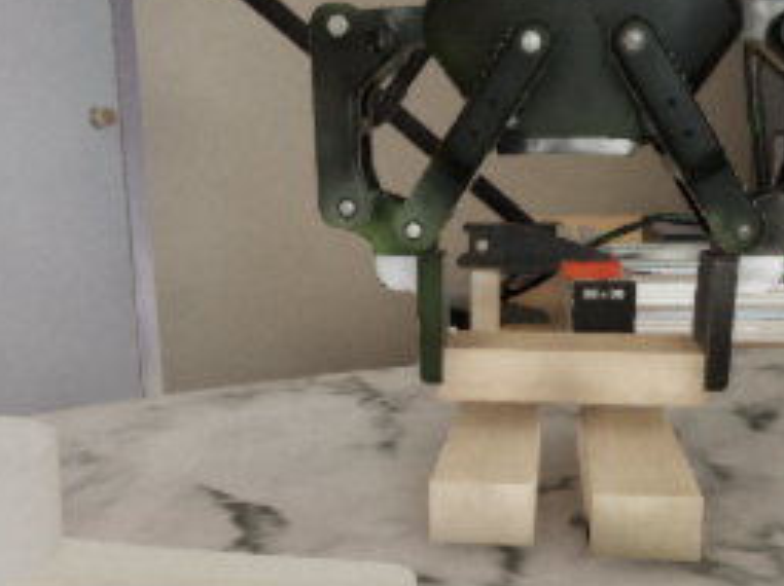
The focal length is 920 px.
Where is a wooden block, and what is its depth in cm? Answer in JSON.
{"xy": [652, 513], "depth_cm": 20.7}
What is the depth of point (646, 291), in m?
0.56
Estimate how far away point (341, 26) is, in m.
0.24
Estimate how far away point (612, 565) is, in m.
0.21
